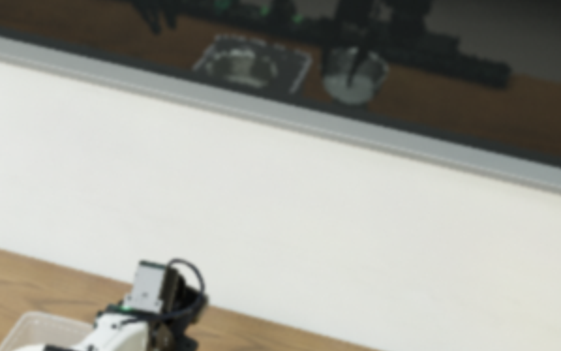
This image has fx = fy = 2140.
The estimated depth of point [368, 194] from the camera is 3.20 m.
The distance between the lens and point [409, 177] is 3.16 m.
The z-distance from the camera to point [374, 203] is 3.21 m.
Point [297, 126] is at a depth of 3.17 m.
